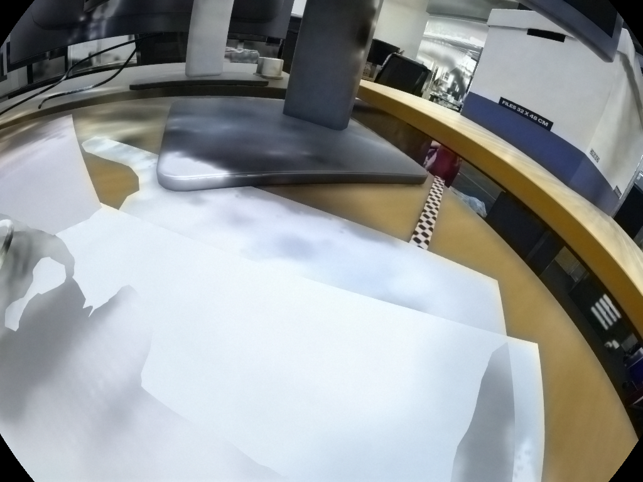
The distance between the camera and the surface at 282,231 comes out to 11.3 centimeters.
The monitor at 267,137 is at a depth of 17.6 centimeters.
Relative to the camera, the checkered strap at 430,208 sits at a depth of 16.4 centimeters.
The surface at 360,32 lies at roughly 16.6 centimeters from the camera.
